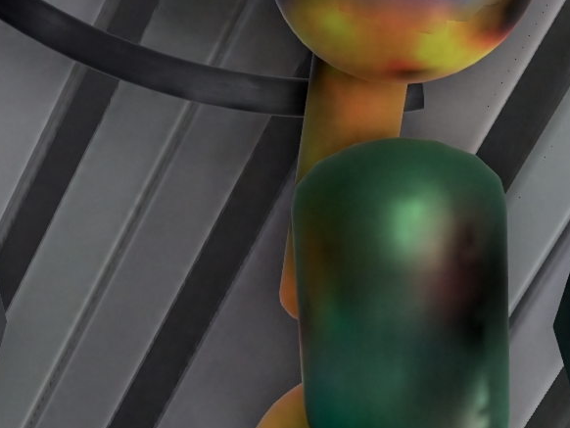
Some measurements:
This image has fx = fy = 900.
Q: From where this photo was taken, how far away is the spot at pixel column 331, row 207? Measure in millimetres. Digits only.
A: 108
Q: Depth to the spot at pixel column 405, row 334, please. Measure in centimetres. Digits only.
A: 10.7
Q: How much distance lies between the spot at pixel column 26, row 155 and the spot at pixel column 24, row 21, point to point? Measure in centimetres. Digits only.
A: 2.3
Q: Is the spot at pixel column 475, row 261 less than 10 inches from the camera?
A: Yes
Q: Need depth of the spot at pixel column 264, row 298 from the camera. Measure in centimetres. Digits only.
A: 14.1
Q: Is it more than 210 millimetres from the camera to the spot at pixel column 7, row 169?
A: No
